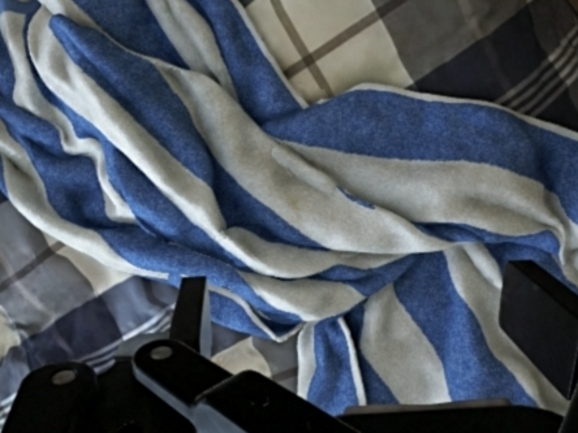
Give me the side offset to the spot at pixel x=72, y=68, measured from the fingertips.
19.0 cm to the left.

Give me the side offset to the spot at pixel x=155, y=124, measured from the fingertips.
11.2 cm to the left.

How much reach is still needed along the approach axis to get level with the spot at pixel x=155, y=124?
~38.9 cm.

